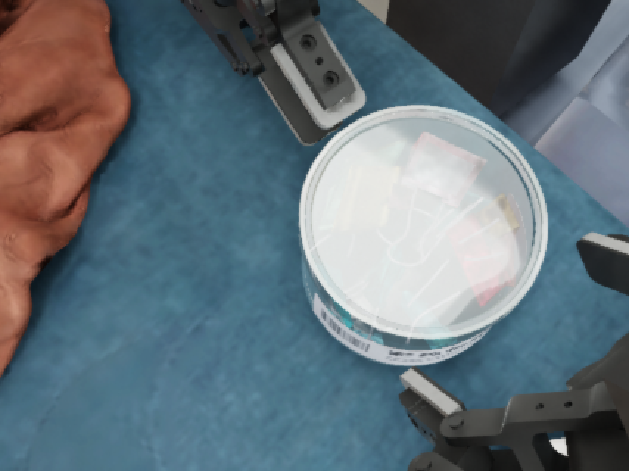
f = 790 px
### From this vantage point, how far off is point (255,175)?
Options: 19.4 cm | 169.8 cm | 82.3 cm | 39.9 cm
39.9 cm

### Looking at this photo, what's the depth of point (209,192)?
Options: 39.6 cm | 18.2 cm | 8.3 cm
39.6 cm

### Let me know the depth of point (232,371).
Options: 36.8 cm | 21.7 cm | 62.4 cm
36.8 cm

